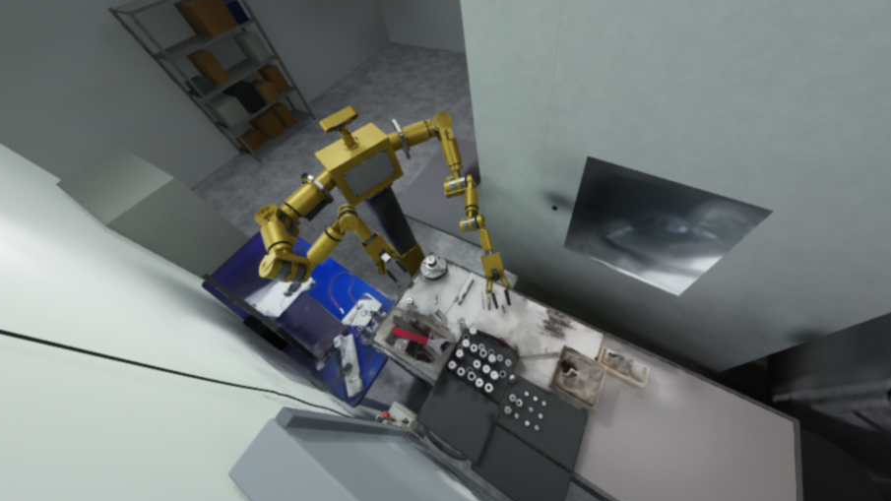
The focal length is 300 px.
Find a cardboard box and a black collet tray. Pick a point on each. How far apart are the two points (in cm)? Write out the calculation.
Cardboard box: pixel (575, 380), depth ≈ 109.4 cm
Black collet tray: pixel (466, 423), depth ≈ 108.4 cm
Difference across the image ≈ 42.5 cm
Depth difference = 109.4 - 108.4 = 1.0 cm
Straight-line distance = √(difference across the image² + depth difference²) = √(42.5² + 1.0²) = 42.5 cm
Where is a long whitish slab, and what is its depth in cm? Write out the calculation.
Location: (348, 353)
Opposite edges: (343, 335), (355, 394)
Size in the image = √((355 - 343)² + (394 - 335)²) = 60 px
Real size ≈ 30.2 cm
Depth = focal length · real size / size in the image = 300 · 30.2 / 60 = 151.0 cm
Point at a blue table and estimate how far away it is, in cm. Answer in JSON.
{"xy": [330, 377], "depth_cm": 157.3}
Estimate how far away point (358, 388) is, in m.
1.502
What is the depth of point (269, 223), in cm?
114.1
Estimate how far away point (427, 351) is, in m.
1.279
